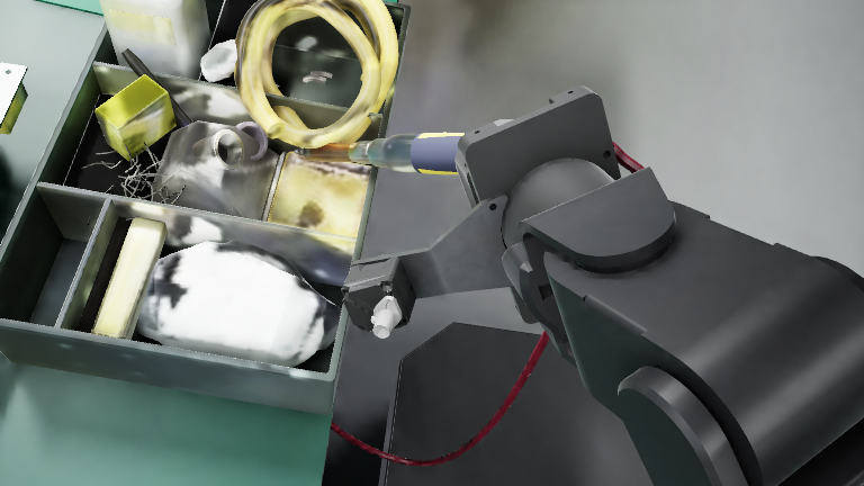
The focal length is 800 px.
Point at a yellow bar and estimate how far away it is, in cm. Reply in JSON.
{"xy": [119, 281], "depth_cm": 46.8}
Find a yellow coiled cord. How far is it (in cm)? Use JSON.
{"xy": [254, 66], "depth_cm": 51.6}
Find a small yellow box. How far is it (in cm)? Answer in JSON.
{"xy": [142, 106], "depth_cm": 49.6}
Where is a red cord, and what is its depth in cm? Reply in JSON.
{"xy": [358, 442], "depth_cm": 76.8}
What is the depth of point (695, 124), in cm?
159.5
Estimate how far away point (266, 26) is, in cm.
54.1
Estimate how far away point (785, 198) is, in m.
1.531
